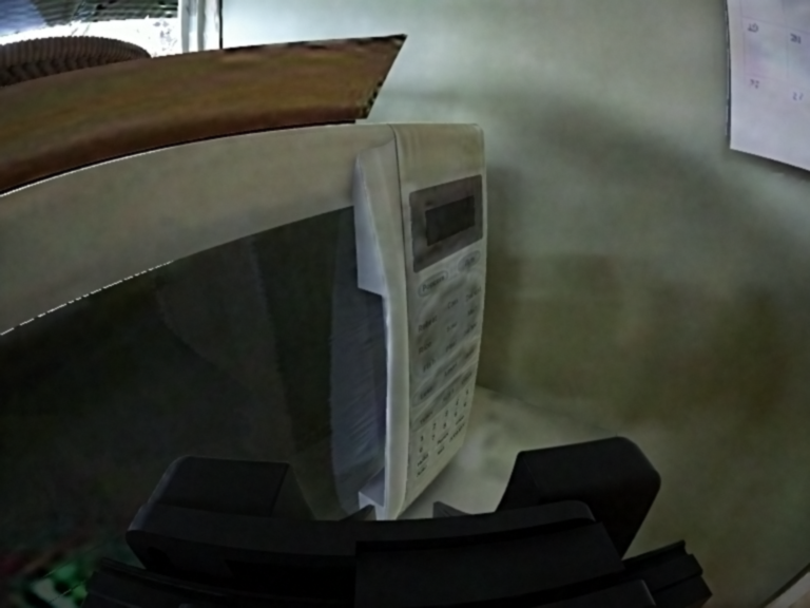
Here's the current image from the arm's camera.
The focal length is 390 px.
- gripper line to the spot at (425, 325), vertical (wrist cam) (cm): 4.4 up
- the spot at (360, 470) approach depth from fingertips (cm): 6.2
- EE-frame delta to the spot at (596, 208) (cm): 18.0 right, 10.3 up, 21.0 forward
- the spot at (425, 325) lateral position vs fingertips (cm): 1.5 right
- axial distance tip to the spot at (425, 325) (cm): 9.2
- TCP lateral offset to the spot at (360, 470) (cm): 2.4 left
